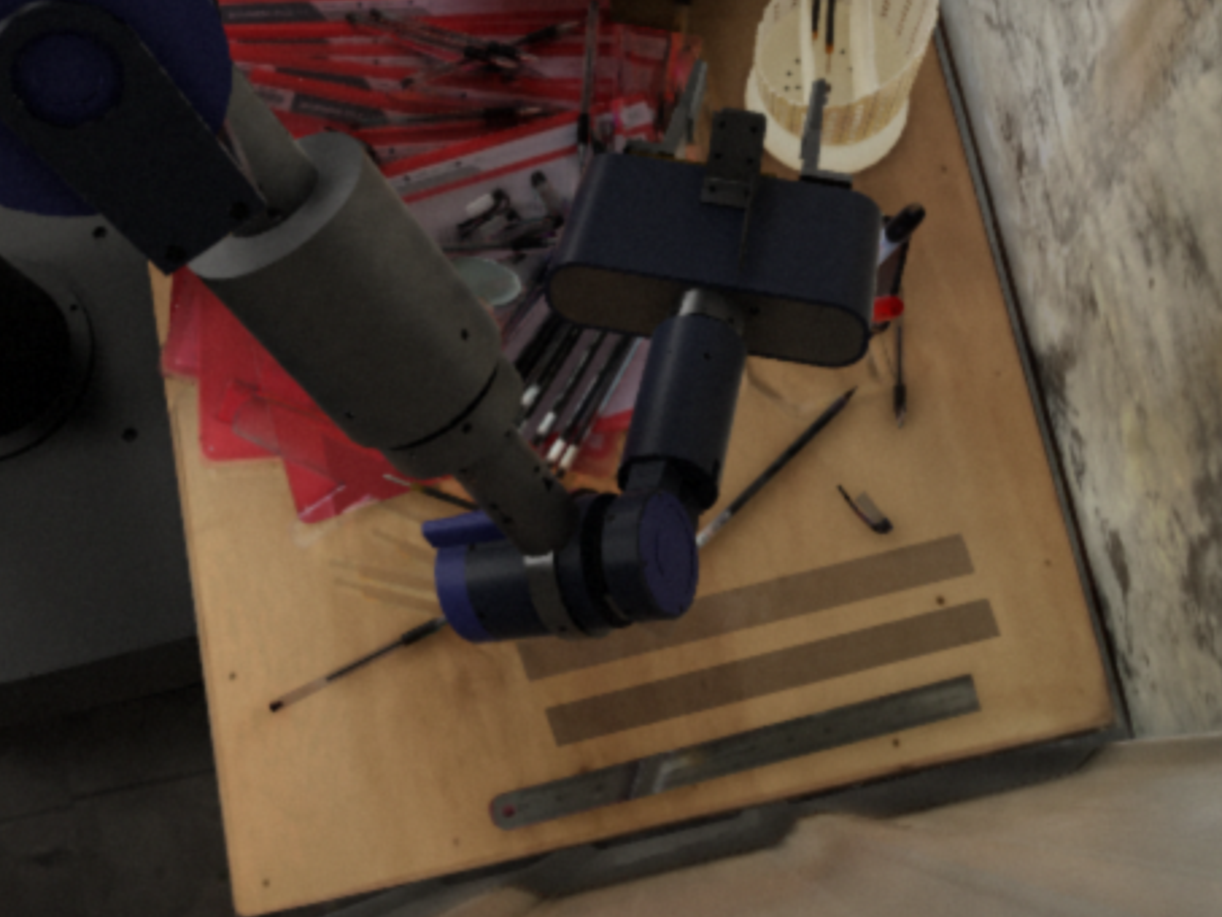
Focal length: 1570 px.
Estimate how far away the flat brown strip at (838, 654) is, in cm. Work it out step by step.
Actual span ≈ 30.2 cm
Opposite edges: (550, 727), (994, 616)
Apparent span = √((994 − 550)² + (727 − 616)²) = 458 px
Distance from the camera = focal length × actual span ÷ apparent span = 1570 × 30.2 ÷ 458 = 103.5 cm
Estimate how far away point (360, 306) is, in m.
0.536
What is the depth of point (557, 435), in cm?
106.1
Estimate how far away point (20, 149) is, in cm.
36.7
